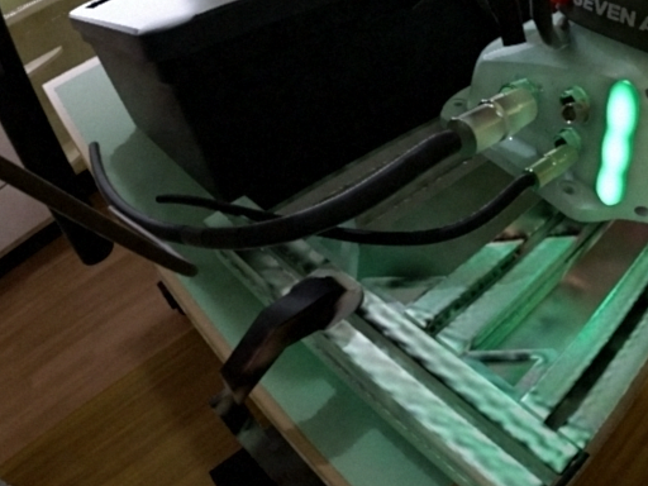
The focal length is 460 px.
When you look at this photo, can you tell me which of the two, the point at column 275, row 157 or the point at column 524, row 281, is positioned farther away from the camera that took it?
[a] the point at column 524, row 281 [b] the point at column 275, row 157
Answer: b
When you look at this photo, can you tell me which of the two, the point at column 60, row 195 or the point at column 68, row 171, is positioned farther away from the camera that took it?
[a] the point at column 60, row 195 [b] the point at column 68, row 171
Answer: b
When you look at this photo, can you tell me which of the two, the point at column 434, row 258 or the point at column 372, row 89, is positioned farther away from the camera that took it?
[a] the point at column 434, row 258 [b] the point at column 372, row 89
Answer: b
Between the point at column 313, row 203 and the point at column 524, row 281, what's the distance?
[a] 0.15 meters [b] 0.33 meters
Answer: a
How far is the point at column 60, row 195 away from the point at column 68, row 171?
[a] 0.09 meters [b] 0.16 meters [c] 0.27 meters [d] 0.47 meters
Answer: c
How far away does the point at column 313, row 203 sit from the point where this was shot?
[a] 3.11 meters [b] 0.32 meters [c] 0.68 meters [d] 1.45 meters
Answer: b
